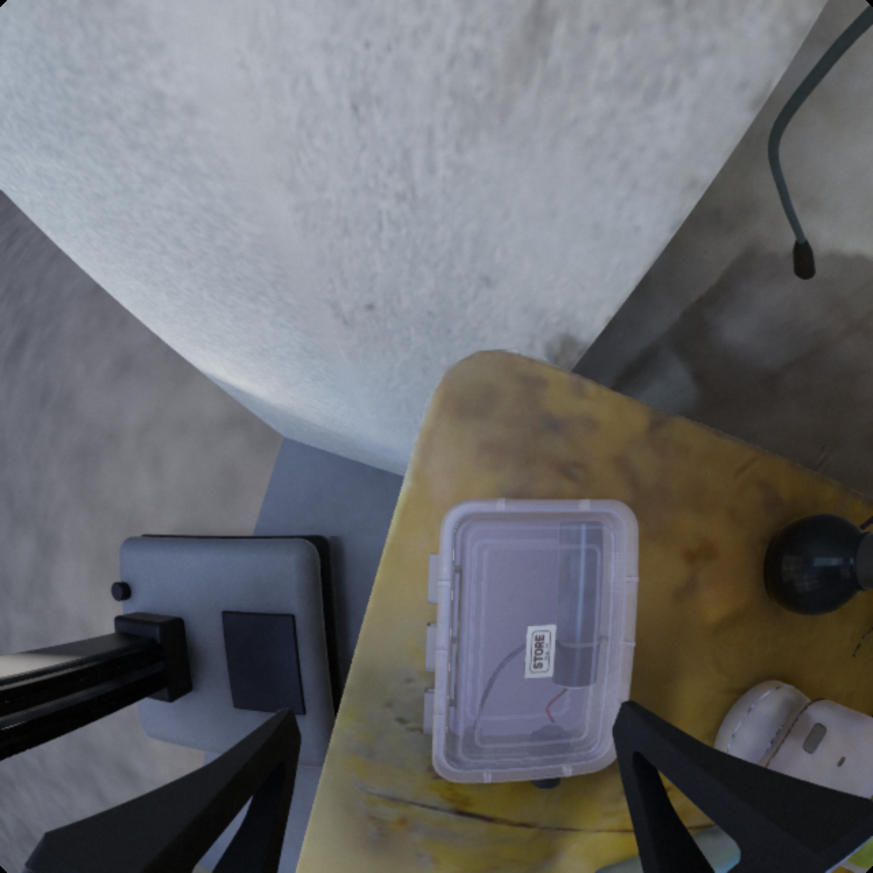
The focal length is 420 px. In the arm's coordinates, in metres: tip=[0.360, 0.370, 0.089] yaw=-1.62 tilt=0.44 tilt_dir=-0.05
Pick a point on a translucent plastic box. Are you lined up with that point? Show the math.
Translucent plastic box: pixel (512, 690)
Going straight down, the gripper lands at: (455, 693)
Error right in the picture ≈ 0.019 m
Error up in the picture ≈ -0.001 m
Picture right, in the arm's axes = (cos(yaw), sin(yaw)) = (cos(-1.62), sin(-1.62)) = (-0.049, -0.999)
Picture up, in the arm's axes = (-sin(yaw), cos(yaw)) = (0.999, -0.049)
Move = error right × picture right + error up × picture up = 0.019 × (-0.049, -0.999) + (-0.001) × (0.999, -0.049) = (-0.002, -0.019) m
Target = tip + move = (0.360, 0.370) + (-0.002, -0.019) = (0.358, 0.351) m
Distance to move = √((-0.002)² + (-0.019)²) = 0.019 m
Lined up (within 0.02 m)? 0.019 < 0.02, so yes
